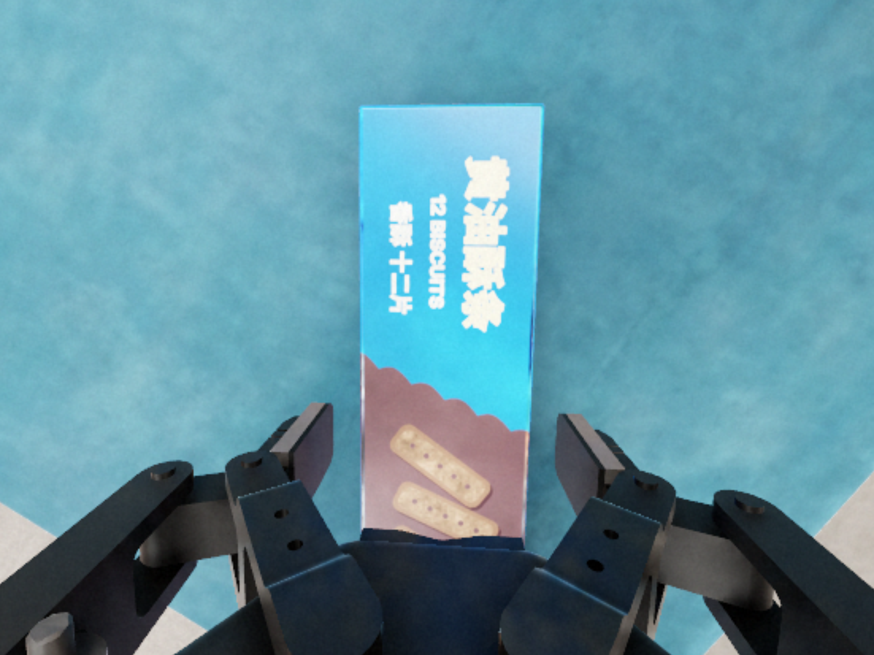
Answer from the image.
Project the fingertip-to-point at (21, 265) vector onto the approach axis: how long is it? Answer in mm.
33 millimetres.
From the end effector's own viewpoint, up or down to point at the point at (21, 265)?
Up.
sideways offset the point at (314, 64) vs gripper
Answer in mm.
53 millimetres left.
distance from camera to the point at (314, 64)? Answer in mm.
165 millimetres.
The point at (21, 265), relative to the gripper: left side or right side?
Left.
